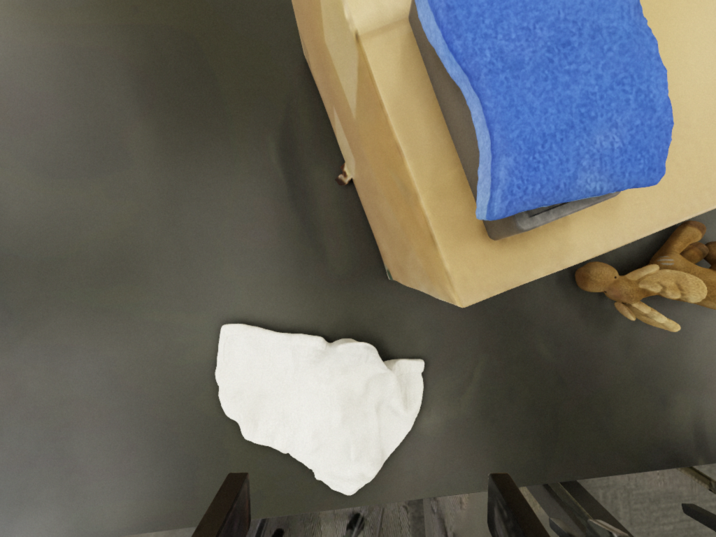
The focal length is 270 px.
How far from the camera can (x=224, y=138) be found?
396 mm

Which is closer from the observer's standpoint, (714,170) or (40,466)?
(714,170)

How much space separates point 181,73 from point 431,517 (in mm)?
1343

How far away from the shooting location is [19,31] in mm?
388

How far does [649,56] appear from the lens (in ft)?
0.310

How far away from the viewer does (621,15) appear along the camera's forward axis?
0.307 ft

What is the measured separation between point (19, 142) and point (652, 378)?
3.350 ft

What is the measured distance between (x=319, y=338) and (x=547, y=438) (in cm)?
38.9

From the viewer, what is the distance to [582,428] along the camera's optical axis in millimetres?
414

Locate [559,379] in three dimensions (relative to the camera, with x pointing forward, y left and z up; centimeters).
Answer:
(41.2, -31.2, -17.2)

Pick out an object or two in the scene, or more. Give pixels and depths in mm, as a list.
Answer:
- brown plush toy (671, 263): 364 mm

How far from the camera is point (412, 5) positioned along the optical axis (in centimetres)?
12.7

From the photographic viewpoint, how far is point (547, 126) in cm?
9.6

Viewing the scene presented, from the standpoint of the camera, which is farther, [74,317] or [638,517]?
[638,517]

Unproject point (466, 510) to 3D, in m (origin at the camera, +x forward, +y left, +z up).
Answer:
(0.890, -0.362, -0.809)

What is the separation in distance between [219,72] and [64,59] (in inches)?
8.91

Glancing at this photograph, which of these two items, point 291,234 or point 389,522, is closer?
point 291,234

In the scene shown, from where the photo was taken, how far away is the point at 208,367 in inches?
15.86
